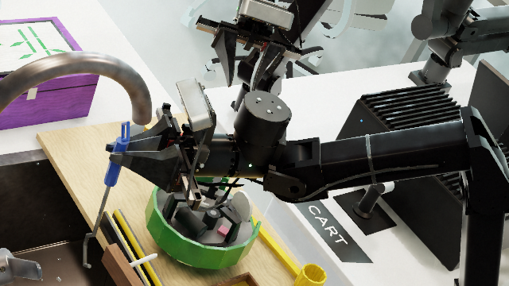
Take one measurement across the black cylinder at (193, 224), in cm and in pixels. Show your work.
Actual span ≈ 4.8 cm
Opposite edges: (177, 210), (203, 233)
Span in pixels = √((203 - 177)² + (233 - 210)²) = 35 px
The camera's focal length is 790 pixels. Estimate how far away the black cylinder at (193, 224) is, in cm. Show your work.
Depth = focal length · actual span / span in pixels = 790 · 4.8 / 35 = 108.3 cm
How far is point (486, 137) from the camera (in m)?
1.051
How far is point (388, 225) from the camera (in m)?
1.465
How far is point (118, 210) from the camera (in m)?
1.120
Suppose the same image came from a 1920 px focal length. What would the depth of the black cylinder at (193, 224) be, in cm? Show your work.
Depth = focal length · actual span / span in pixels = 1920 · 4.8 / 35 = 263.3 cm
